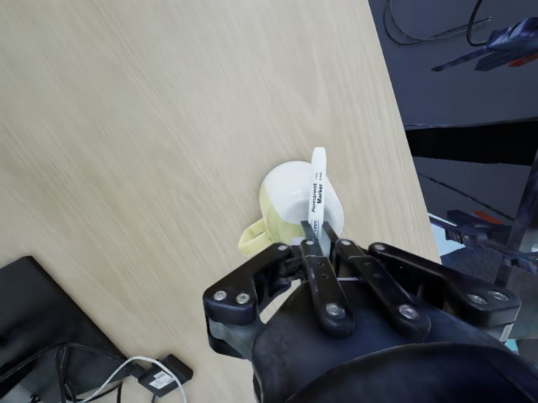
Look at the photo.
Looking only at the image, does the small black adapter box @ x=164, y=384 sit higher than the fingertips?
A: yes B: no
B: no

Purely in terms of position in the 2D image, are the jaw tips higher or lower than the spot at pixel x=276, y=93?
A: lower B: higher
A: lower

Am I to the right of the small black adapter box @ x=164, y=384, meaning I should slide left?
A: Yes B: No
A: Yes

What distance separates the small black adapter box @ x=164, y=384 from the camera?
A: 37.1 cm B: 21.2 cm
A: 37.1 cm

